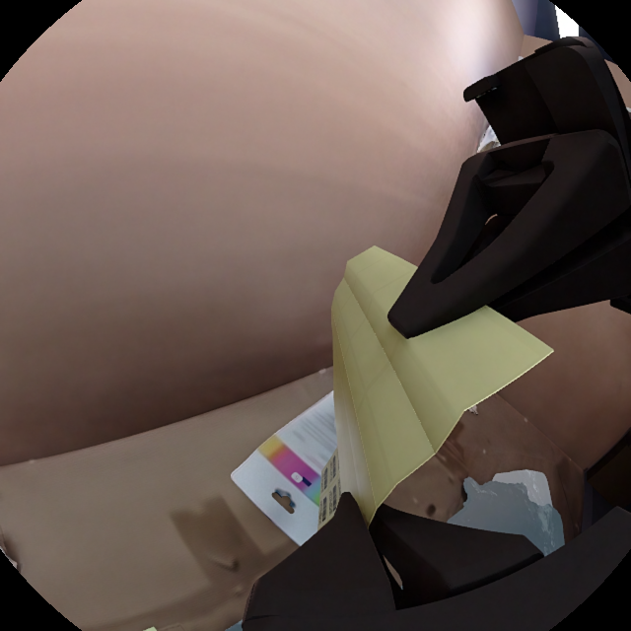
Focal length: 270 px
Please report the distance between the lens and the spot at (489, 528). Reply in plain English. Roughly 222 mm.
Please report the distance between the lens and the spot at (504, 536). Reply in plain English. Roughly 28 mm.
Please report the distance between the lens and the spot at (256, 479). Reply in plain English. Roughly 252 mm.
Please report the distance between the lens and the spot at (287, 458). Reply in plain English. Roughly 286 mm.
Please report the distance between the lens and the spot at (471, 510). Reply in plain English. Roughly 248 mm.
